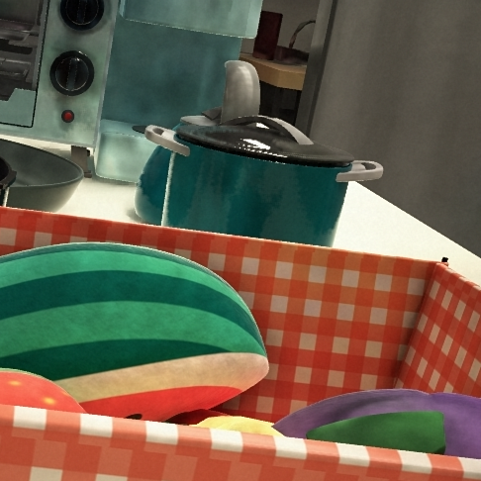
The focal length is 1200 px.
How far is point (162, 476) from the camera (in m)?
0.195
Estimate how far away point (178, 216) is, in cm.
73.4
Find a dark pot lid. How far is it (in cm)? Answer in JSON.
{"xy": [268, 140], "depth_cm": 72.0}
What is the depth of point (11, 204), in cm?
75.0
